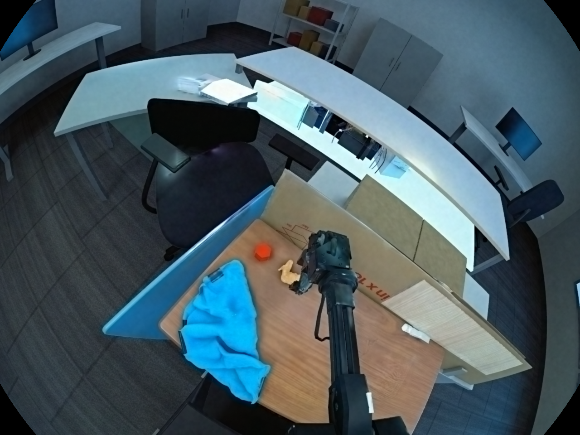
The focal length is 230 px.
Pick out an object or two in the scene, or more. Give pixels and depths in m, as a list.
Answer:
- blue cloth (229,336): 0.357 m
- cardboard panel (418,302): 0.446 m

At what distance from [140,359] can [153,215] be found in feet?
2.602

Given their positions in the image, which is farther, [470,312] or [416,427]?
[416,427]

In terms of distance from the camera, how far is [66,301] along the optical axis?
0.765m

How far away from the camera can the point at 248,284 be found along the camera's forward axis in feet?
1.523

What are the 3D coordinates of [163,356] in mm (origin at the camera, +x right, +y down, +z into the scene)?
(-598, 656, 835)

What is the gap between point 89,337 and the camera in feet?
2.407

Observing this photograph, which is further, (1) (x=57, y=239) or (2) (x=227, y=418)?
(1) (x=57, y=239)

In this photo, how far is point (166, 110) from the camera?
0.719 metres

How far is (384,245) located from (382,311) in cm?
21.1

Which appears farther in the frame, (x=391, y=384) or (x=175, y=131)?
(x=175, y=131)

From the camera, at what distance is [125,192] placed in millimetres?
1184

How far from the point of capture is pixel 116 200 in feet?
3.747

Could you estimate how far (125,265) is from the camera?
0.987 meters

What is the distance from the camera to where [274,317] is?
0.443 metres

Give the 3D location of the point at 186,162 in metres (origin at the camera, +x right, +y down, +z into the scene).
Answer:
(-0.335, -0.176, 0.677)

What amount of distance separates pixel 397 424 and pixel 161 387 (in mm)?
1117

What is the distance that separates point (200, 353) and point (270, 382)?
0.147 meters
